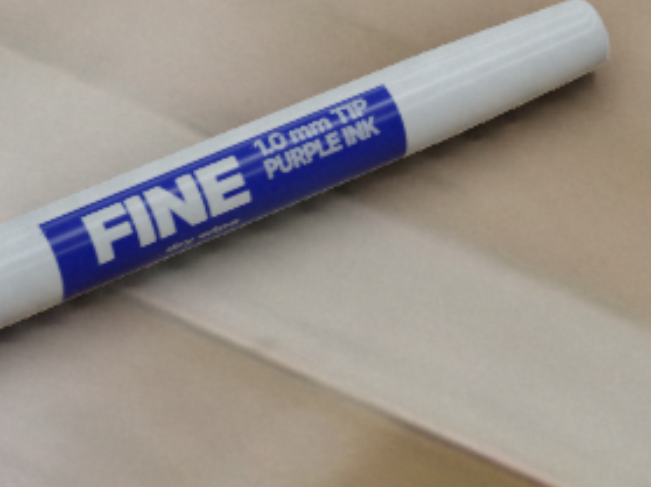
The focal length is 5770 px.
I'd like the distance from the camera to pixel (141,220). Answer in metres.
That's 0.688 m.
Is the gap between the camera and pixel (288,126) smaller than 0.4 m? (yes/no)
no
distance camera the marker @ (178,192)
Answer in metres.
The depth is 0.690 m.
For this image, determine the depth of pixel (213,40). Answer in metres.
Estimated at 0.719 m.
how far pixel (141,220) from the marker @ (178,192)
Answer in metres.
0.006 m
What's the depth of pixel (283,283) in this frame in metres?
The camera is 0.696 m from pixel (283,283).
